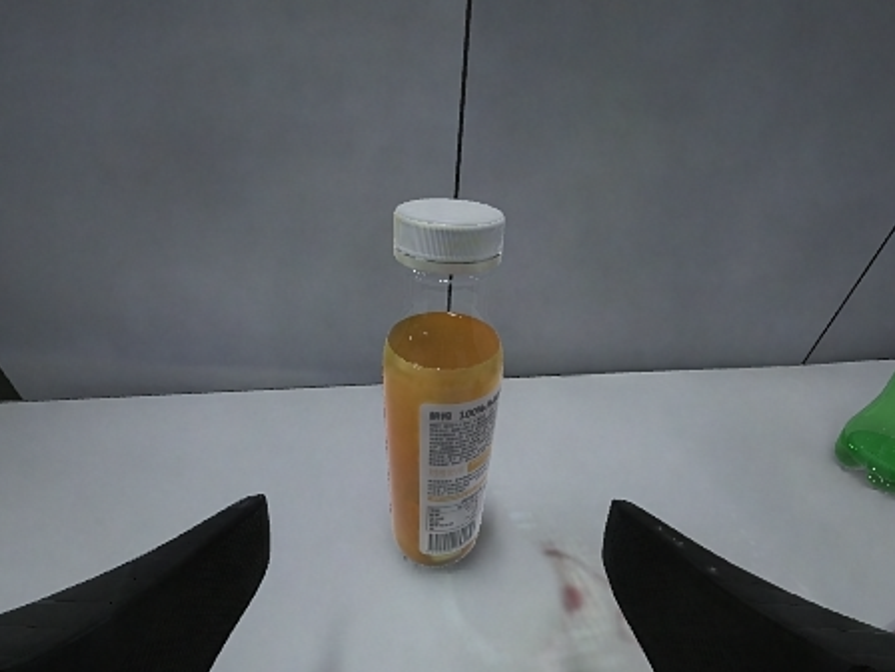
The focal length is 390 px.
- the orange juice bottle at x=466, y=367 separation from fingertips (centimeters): 5.6
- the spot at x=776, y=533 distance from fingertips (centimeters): 26.0
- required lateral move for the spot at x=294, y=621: left
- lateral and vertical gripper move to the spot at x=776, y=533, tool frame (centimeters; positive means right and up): [21.8, -9.1]
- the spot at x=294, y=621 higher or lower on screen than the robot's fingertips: lower
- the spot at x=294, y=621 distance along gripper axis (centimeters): 6.1
